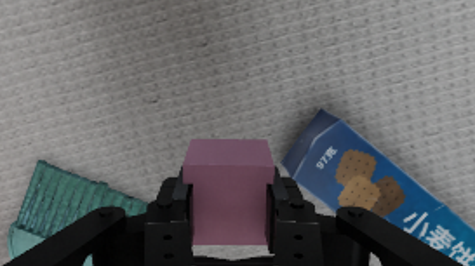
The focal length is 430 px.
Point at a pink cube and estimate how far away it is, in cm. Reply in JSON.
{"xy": [227, 172], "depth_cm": 16.6}
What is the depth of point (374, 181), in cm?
29.6
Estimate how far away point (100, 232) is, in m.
0.129
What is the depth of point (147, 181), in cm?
34.0
